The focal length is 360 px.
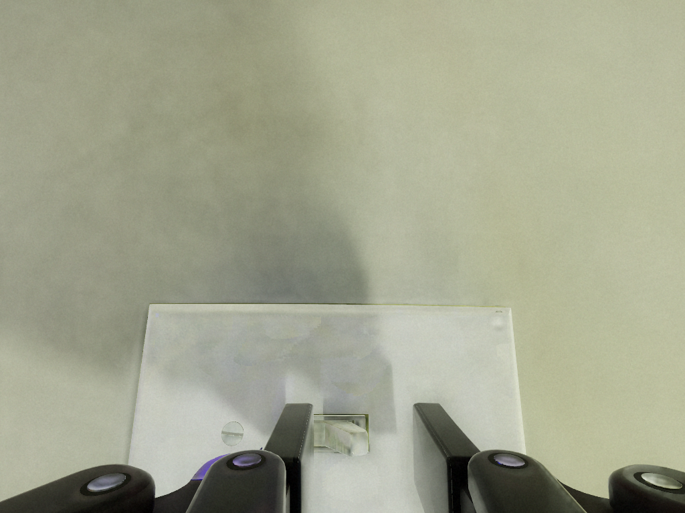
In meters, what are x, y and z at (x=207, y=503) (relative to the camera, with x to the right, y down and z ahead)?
(-0.017, 0.031, 0.045)

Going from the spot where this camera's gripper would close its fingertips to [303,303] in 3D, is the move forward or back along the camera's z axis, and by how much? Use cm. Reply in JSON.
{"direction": "forward", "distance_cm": 2.6}

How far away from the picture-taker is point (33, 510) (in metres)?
0.044

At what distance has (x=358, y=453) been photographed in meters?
0.101

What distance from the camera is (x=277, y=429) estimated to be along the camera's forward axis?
78 mm

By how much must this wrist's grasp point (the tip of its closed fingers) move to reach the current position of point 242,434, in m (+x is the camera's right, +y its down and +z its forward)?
(-0.037, 0.005, 0.014)

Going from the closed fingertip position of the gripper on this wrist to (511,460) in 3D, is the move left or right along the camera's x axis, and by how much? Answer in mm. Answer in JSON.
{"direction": "right", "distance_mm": 21}

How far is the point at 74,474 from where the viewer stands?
0.052 meters

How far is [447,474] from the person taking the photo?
2.50 inches

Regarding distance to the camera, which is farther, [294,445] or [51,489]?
[294,445]

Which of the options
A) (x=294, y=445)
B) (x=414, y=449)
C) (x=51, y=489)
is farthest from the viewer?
(x=414, y=449)

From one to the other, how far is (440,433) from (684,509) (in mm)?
38

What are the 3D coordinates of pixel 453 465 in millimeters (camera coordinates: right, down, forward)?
(19, 37, 63)

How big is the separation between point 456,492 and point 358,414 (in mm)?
57

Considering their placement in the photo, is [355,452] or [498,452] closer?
[498,452]

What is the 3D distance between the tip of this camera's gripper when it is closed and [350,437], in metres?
0.004

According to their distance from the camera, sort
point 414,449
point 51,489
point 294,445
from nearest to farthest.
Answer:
point 51,489, point 294,445, point 414,449

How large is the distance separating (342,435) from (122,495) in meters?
0.067

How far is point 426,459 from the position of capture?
80 mm

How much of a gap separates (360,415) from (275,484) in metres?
0.070

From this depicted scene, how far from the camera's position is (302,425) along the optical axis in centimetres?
8.1

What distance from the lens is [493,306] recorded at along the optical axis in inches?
4.95

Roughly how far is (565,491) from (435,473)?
0.029m

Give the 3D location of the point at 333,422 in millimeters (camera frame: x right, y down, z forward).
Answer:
(-3, 52, 114)

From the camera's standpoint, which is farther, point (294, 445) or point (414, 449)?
point (414, 449)

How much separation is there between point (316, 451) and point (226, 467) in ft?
0.214

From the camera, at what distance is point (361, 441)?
0.103 meters
